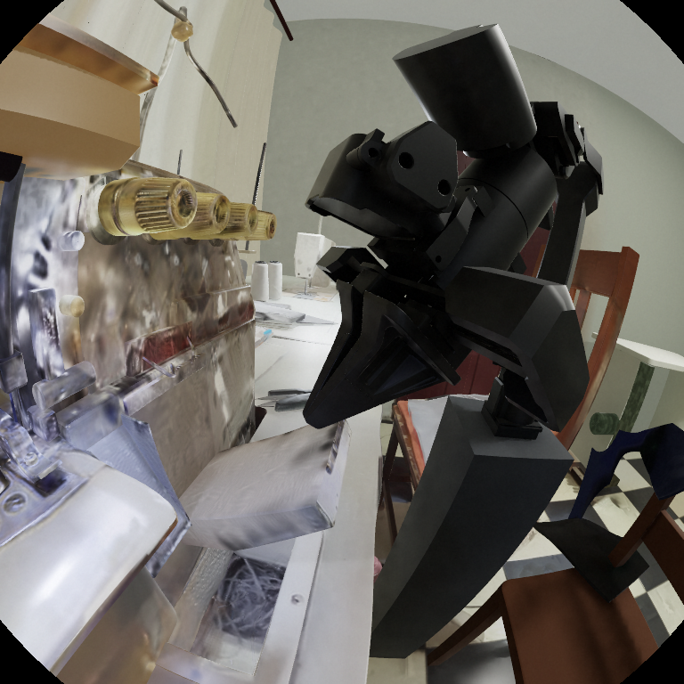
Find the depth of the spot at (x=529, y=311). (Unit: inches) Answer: Approx. 2.6 inches.
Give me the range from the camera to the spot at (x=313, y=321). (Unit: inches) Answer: Approx. 25.8 inches.
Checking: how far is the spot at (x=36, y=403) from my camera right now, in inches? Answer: Approx. 2.5 inches.
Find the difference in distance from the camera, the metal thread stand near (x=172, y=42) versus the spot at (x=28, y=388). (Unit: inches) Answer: Approx. 4.7 inches.
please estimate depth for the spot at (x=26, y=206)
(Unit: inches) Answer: Approx. 2.0 inches.
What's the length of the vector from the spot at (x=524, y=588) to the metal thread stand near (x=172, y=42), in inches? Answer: Approx. 36.9 inches.
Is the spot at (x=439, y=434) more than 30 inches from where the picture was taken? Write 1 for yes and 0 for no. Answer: 0
